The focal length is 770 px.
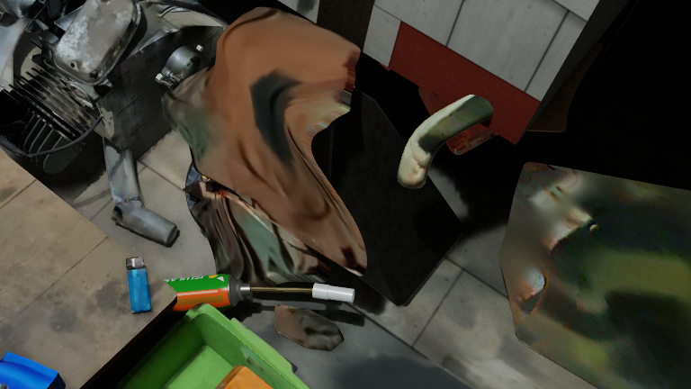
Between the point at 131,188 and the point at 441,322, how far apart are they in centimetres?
55.3

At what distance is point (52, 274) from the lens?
100.2 centimetres

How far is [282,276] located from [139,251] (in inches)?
10.39

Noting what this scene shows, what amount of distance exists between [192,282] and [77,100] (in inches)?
12.75

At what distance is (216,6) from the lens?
5.083 ft

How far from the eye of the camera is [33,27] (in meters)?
1.394

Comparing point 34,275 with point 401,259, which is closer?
point 34,275

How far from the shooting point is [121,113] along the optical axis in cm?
121.0

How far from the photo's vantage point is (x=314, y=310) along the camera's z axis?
4.107ft

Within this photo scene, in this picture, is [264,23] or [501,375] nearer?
[264,23]

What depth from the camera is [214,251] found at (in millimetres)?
1222

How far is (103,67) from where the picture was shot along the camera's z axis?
1092 mm

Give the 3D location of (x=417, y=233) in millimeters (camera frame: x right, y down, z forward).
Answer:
(114, 62, 1236)

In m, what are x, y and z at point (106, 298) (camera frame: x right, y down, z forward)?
(-0.307, 0.134, 0.995)

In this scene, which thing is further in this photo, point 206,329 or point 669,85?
point 669,85

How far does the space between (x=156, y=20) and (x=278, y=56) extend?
290mm

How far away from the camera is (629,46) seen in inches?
59.13
